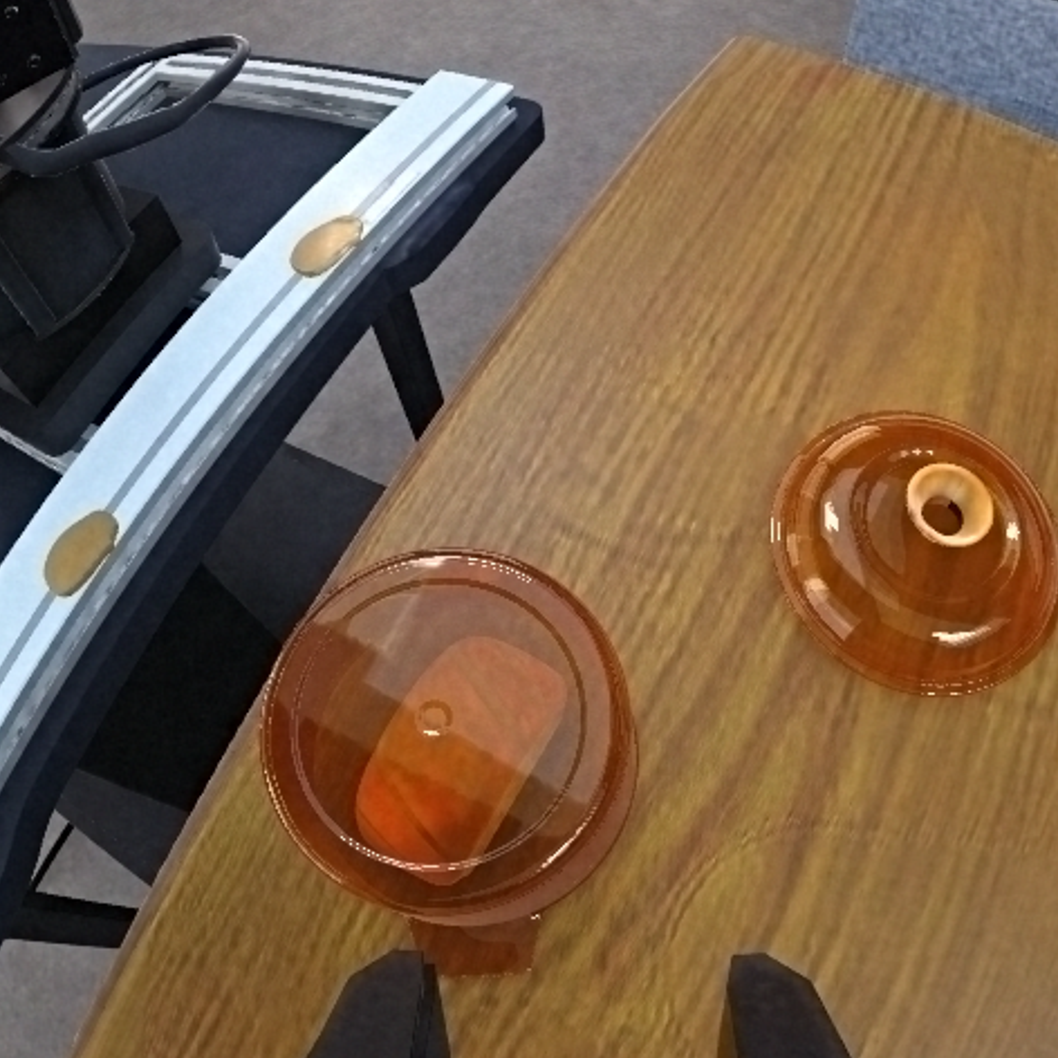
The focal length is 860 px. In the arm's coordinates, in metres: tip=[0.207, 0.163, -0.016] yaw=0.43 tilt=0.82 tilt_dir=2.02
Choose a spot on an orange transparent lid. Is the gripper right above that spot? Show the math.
Orange transparent lid: at (850, 521)
Going straight down, the gripper lands at: (598, 987)
Error right in the image ≈ 0.065 m
Error up in the image ≈ 0.112 m
Image right, in the arm's axes = (cos(yaw), sin(yaw)) = (cos(0.43), sin(0.43)) = (0.909, 0.417)
Image up, in the arm's axes = (-sin(yaw), cos(yaw)) = (-0.417, 0.909)
Move = error right × image right + error up × image up = 0.065 × (0.909, 0.417) + 0.112 × (-0.417, 0.909) = (0.012, 0.129) m
Target = tip + move = (0.207, 0.163) + (0.012, 0.129) = (0.219, 0.292) m
Distance to move = √(0.012² + 0.129²) = 0.130 m
Lined up (within 0.02 m)? 0.130 ≥ 0.02, so no
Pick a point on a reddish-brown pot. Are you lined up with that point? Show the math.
Reddish-brown pot: at (480, 664)
Going straight down, the gripper lands at: (598, 987)
Error right in the image ≈ -0.023 m
Error up in the image ≈ 0.068 m
Image right, in the arm's axes = (cos(yaw), sin(yaw)) = (cos(0.43), sin(0.43)) = (0.909, 0.417)
Image up, in the arm's axes = (-sin(yaw), cos(yaw)) = (-0.417, 0.909)
Move = error right × image right + error up × image up = -0.023 × (0.909, 0.417) + 0.068 × (-0.417, 0.909) = (-0.049, 0.052) m
Target = tip + move = (0.207, 0.163) + (-0.049, 0.052) = (0.158, 0.215) m
Distance to move = √((-0.049)² + 0.052²) = 0.071 m
Lined up (within 0.02 m)? 0.071 ≥ 0.02, so no
